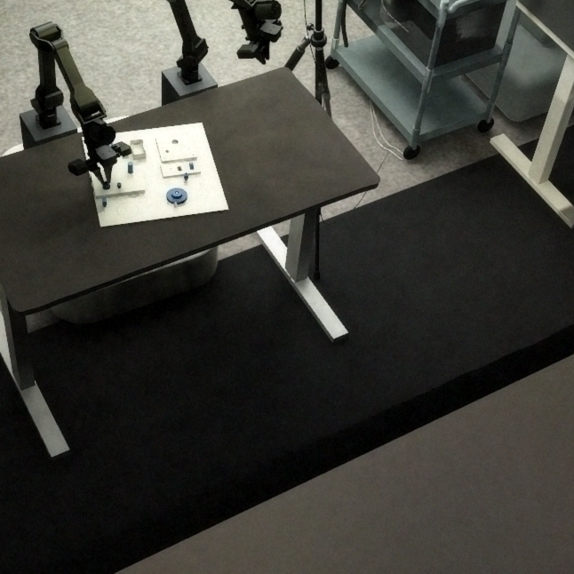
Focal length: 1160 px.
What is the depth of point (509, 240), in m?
4.509
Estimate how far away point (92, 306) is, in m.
4.050
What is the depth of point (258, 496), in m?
3.700
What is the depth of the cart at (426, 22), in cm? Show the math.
True size ≈ 75.7 cm
Endpoints: (336, 12), (515, 32)
Size in the image = √((515 - 336)² + (32 - 12)²) = 180 px
Distance = focal length · true size / size in the image = 1160 · 75.7 / 180 = 487.8 cm
